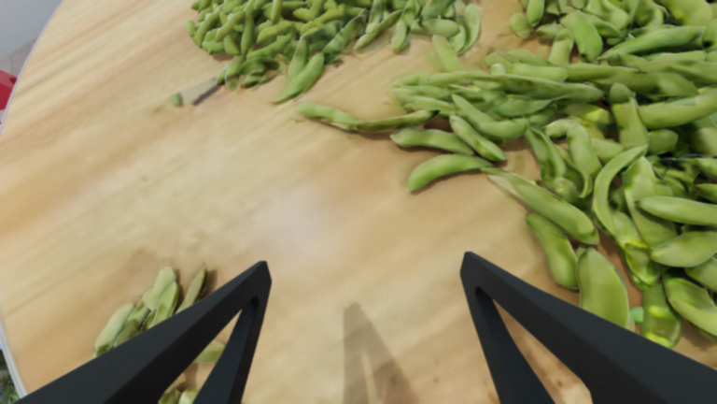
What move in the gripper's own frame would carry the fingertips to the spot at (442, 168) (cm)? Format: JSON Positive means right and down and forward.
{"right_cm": 5.5, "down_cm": -1.9, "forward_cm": 7.4}

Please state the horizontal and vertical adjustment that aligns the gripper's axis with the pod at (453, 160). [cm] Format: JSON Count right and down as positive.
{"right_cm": 6.2, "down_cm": -2.3}

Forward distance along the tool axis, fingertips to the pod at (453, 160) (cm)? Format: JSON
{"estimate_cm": 7.7}

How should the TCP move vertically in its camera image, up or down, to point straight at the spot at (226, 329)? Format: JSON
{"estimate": "down"}

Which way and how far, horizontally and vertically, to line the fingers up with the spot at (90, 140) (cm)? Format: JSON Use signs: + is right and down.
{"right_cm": -29.1, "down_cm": -1.0}

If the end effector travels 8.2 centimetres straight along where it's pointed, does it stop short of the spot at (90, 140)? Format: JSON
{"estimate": true}

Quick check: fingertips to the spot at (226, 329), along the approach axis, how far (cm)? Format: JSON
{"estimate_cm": 1.6}

